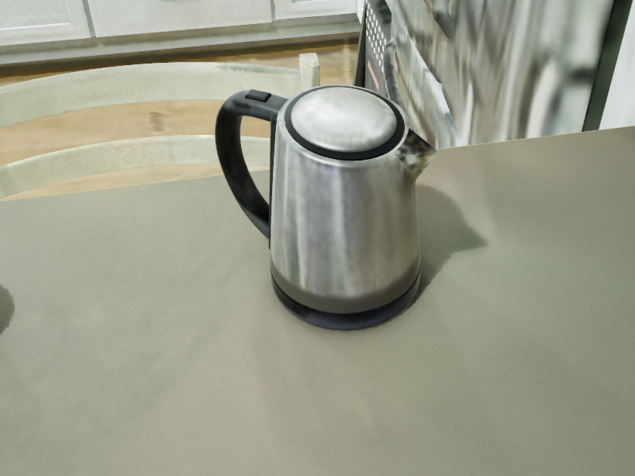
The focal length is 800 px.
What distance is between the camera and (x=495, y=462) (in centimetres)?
60.7

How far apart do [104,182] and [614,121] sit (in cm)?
167.6

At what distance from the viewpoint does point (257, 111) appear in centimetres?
65.3

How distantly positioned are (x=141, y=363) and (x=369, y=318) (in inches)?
7.86

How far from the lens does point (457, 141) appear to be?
139.3 centimetres

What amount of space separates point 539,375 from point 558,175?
10.97 inches

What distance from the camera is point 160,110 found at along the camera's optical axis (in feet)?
8.554

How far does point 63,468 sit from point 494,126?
819mm

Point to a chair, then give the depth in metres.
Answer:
[13,177], 1.031 metres

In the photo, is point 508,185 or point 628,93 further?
point 628,93

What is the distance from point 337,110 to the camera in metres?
0.634

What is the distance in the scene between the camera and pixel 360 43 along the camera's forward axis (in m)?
2.306

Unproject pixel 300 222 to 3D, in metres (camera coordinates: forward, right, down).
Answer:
(0.648, -0.014, -0.013)

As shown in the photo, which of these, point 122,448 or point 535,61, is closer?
point 122,448

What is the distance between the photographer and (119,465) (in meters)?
0.616

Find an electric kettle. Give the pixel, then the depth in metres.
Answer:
(346,222), 0.633 metres

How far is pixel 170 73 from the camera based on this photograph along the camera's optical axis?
1020mm

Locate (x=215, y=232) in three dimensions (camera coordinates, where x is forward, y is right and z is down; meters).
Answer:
(0.807, -0.103, -0.005)
